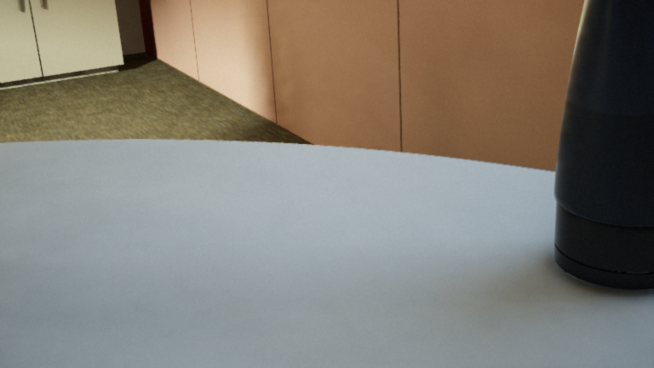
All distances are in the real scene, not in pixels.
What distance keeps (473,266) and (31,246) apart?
0.227m

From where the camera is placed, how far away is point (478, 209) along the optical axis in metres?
0.443

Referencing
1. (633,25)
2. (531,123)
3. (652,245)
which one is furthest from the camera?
(531,123)

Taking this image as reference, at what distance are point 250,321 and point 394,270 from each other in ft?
0.246

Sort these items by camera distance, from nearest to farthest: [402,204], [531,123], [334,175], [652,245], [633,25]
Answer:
[633,25] < [652,245] < [402,204] < [334,175] < [531,123]

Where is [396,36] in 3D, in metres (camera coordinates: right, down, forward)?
(0.190, -0.404, 2.255)

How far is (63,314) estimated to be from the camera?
1.177 ft

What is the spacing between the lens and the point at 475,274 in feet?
1.222

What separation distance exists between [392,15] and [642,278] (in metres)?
1.971

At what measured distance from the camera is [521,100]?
1.845 m

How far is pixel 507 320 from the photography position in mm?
334

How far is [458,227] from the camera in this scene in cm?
42.3

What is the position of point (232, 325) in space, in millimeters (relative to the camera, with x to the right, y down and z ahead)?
(-39, 59, 342)

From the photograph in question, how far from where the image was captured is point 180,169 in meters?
0.531

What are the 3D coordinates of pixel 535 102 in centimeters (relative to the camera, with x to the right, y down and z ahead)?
(45.6, -17.8, 180.5)

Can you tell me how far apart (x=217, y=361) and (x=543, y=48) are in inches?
61.17

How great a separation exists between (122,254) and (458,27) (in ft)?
5.539

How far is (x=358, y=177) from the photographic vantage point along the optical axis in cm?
49.8

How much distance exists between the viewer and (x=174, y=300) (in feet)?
1.200

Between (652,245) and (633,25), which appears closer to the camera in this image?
(633,25)

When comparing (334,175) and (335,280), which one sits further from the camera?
(334,175)

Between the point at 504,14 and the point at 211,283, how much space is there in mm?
1580

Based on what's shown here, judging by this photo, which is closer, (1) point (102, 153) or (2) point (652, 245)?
(2) point (652, 245)
